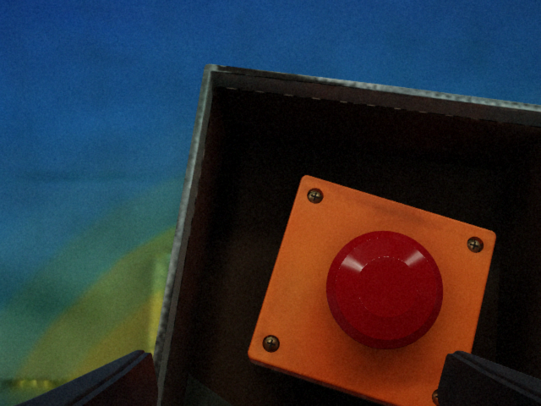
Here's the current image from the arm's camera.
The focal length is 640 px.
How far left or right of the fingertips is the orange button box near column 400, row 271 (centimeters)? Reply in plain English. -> 3.9 centimetres to the right, approximately.
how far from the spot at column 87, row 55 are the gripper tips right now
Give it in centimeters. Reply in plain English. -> Distance is 27.2 centimetres.
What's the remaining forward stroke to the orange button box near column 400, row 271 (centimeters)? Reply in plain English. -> I'd say 8.7 centimetres.
